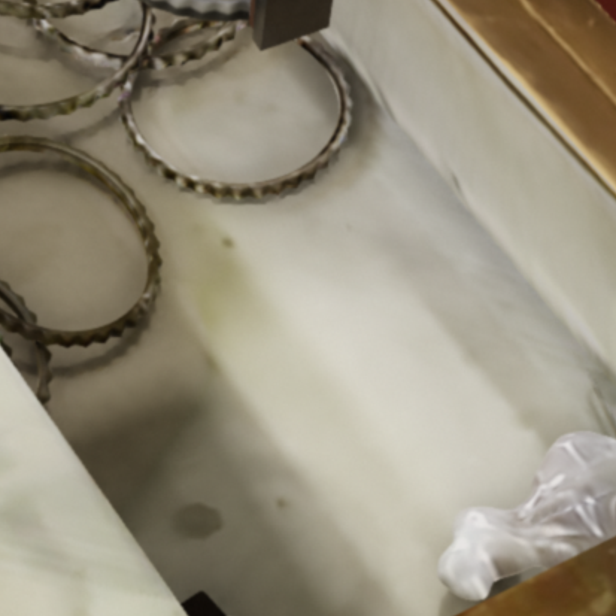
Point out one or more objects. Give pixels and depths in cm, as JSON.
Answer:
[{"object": "small plastic bag", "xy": [588, 486], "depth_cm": 88.9}]

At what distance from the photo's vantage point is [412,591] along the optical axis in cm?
88.9

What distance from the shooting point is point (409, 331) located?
3.078 feet

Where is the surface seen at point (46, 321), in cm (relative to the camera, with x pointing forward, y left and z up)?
(93.3, 6.8, -0.4)

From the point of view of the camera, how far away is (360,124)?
3.218ft

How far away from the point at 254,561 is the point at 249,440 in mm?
37

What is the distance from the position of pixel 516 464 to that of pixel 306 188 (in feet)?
0.339

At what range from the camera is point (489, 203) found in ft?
3.095

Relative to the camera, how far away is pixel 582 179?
2.869 feet

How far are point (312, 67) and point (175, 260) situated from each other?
0.079 m

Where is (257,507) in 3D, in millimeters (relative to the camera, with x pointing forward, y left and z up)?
(901, 13, -50)

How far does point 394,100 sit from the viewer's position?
0.968m

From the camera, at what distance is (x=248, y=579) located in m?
0.888

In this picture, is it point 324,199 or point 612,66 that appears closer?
point 612,66

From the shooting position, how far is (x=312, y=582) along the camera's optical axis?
0.889 metres

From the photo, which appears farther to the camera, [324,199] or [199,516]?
[324,199]

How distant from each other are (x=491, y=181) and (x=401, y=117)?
0.157ft

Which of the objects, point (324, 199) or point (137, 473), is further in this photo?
point (324, 199)
